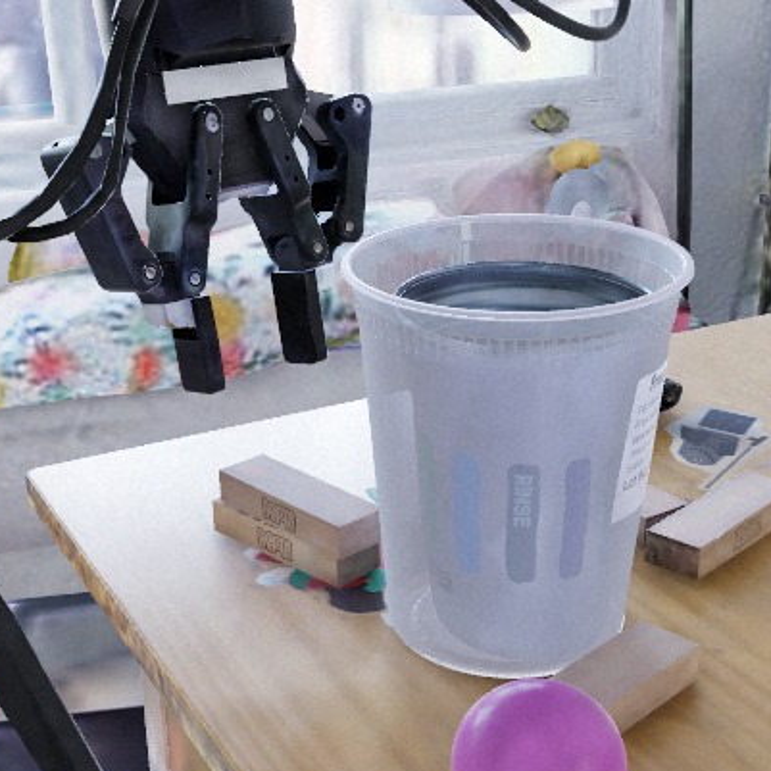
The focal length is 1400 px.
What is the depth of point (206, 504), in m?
0.627
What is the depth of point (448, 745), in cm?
45.5
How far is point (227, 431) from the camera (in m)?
0.703
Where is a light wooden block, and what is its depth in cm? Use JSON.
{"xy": [758, 504], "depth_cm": 57.2}
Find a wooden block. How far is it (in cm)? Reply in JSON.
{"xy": [302, 510], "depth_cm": 55.1}
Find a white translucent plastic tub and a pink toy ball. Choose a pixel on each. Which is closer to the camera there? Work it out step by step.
White translucent plastic tub: at (537, 441), depth ≈ 43.9 cm
Pink toy ball: at (510, 770), depth ≈ 37.9 cm
Depths: 37.9 < 43.9
Closer: pink toy ball
